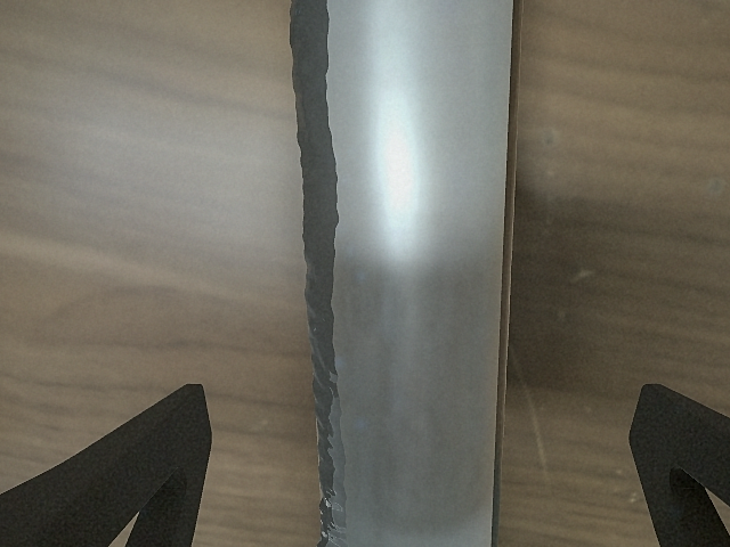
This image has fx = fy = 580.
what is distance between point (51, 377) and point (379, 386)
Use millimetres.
106mm
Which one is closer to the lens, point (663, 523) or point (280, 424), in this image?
point (663, 523)
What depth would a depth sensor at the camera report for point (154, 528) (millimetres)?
92mm
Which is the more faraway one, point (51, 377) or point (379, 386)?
point (51, 377)
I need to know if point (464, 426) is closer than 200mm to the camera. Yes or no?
yes
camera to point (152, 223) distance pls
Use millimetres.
154mm
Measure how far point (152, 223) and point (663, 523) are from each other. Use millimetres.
133mm
